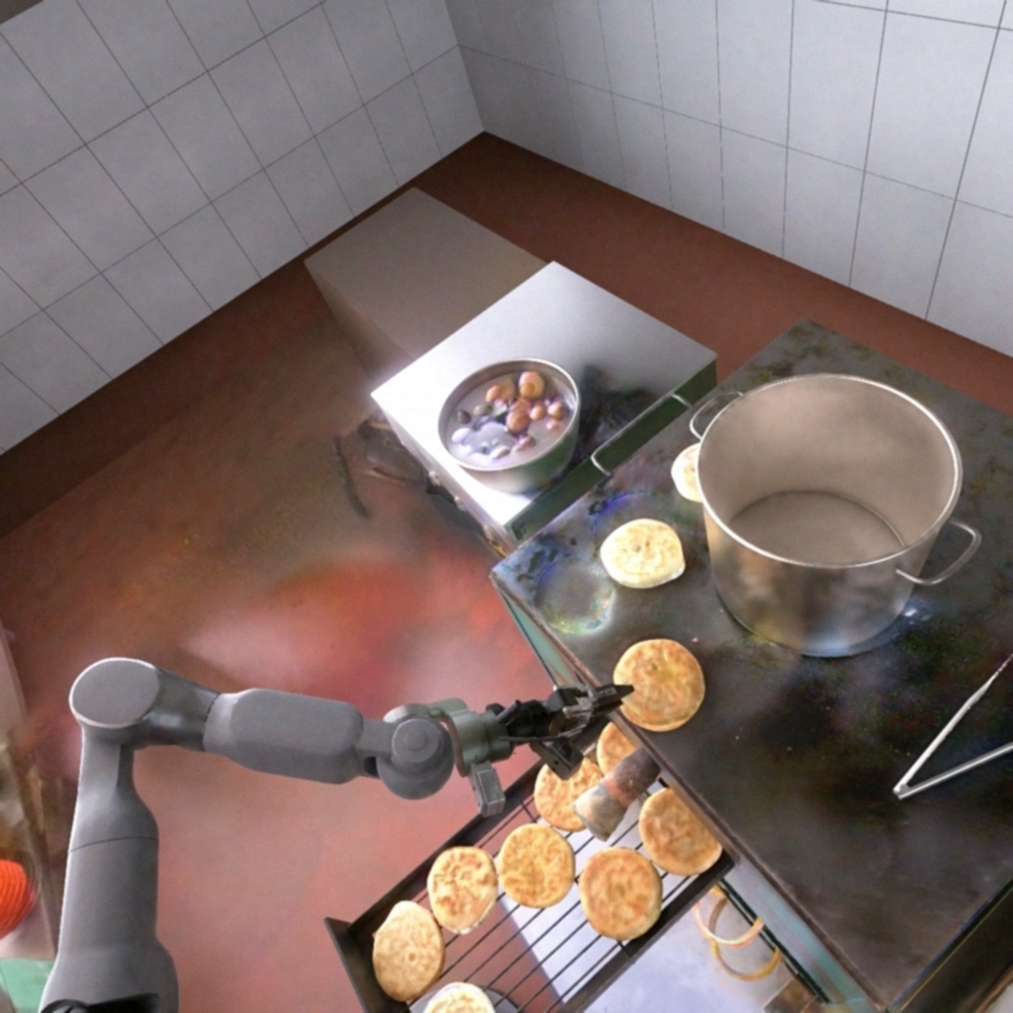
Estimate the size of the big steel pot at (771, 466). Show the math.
Actual span ≈ 35.7 cm
Edge pixels: (808, 374), (864, 639)
Span in the image = √((864 − 808)² + (639 − 374)²) = 271 px
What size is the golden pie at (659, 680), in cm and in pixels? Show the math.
Actual span ≈ 11.9 cm
Edge pixels: (628, 649), (692, 714)
Span in the image = √((692 − 628)² + (714 − 649)²) = 91 px
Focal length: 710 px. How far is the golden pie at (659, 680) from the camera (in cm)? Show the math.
Depth = focal length × actual span ÷ span in the image = 710 × 11.9 ÷ 91 = 92.8 cm
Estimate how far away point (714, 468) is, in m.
0.985
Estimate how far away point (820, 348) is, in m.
1.269
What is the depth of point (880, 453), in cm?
97.0
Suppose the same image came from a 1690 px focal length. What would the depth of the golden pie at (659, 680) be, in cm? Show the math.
Depth = focal length × actual span ÷ span in the image = 1690 × 11.9 ÷ 91 = 221.0 cm
